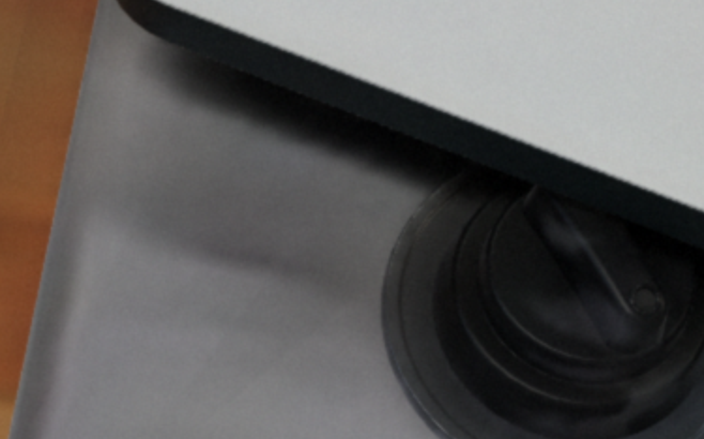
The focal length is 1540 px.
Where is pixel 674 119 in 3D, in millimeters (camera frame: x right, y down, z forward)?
(38, -12, 179)

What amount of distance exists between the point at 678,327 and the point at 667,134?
0.025m

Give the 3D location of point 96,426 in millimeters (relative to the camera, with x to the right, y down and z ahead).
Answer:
(-31, 25, 189)

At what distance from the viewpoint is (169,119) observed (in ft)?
0.694

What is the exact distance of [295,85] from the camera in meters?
0.184

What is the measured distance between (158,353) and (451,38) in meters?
0.054

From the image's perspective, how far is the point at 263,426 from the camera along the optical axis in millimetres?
190

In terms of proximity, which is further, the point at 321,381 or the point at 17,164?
the point at 17,164

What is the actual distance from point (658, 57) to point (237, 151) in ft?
0.196

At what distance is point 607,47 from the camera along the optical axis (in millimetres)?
183

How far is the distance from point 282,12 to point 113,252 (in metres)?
0.041

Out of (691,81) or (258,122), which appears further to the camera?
(258,122)

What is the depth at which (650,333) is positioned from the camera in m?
0.179

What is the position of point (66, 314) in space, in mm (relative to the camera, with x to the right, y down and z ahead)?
(-36, 12, 196)

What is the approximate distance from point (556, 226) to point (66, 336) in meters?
0.062

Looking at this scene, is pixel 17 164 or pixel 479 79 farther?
pixel 17 164

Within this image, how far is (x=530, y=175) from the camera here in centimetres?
18.0

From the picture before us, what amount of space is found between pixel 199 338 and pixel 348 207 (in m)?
0.027

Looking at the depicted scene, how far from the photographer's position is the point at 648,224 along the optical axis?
7.05 inches

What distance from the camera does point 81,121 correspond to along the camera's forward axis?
8.28 inches

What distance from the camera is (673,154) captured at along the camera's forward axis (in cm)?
17.6
